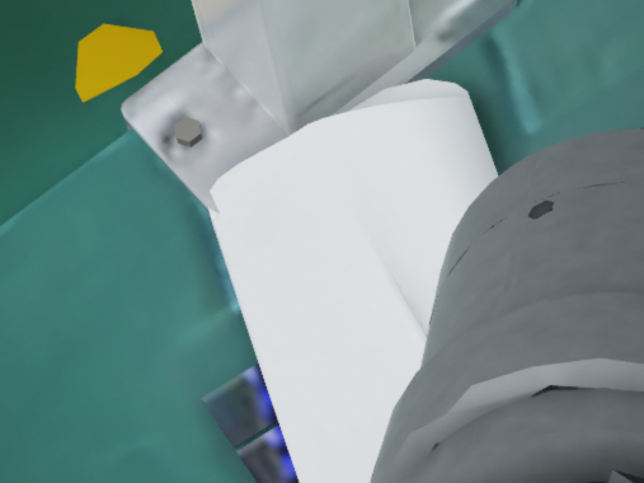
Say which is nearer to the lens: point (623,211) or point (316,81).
point (623,211)

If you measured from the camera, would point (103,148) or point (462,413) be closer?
point (462,413)

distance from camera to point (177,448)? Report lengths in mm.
around 869 millimeters

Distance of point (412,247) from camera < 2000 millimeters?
yes

